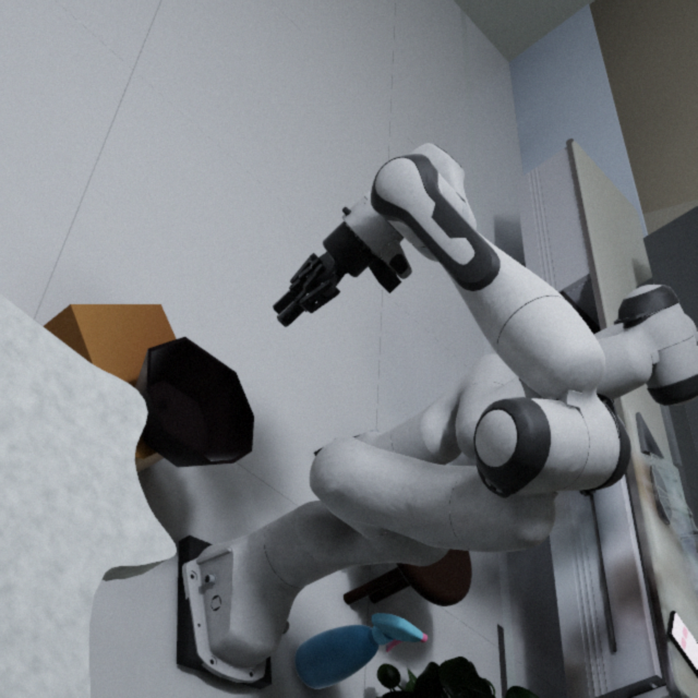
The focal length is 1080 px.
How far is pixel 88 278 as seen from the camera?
1.862 metres

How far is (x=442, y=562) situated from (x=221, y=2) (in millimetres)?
1603

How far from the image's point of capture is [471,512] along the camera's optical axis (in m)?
1.344

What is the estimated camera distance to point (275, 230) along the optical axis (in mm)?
2423

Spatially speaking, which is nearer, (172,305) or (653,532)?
(172,305)

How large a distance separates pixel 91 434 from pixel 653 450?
161.3cm

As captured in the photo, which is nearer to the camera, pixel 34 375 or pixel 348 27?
pixel 34 375

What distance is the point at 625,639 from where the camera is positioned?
6.682 ft

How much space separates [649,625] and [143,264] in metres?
1.160

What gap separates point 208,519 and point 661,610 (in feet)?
2.912

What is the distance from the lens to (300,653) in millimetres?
1775

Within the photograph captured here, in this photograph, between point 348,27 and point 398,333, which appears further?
point 348,27

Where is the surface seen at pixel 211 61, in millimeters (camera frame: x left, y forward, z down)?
(329, 2578, -686)

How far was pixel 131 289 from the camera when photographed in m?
1.936

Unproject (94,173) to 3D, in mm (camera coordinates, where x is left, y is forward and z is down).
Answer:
(475, 2018, -327)

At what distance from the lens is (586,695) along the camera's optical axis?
2.027 m

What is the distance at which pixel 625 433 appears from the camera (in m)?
1.338

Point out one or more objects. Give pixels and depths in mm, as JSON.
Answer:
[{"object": "phone", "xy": [676, 636], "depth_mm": 2002}, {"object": "blue spray bottle", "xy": [320, 656], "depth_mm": 1745}]
